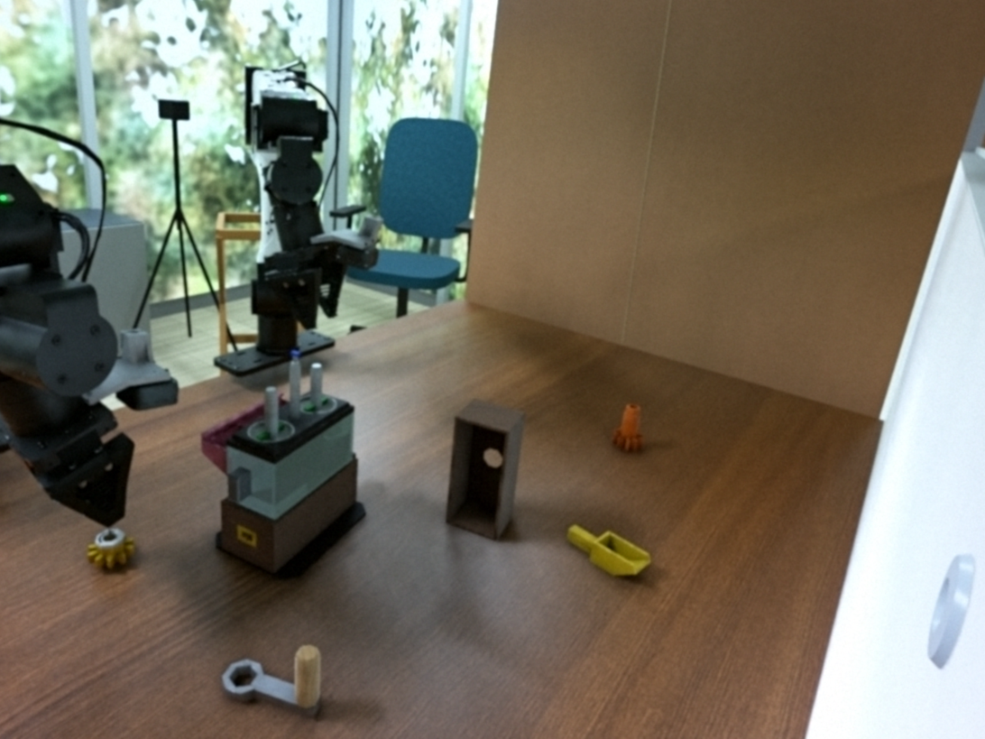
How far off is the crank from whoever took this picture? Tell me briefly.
About 18.3 inches.
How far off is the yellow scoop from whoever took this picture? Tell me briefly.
About 23.9 inches.
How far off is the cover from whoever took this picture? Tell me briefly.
About 27.6 inches.
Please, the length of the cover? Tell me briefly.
Somewhere around 5.4 inches.
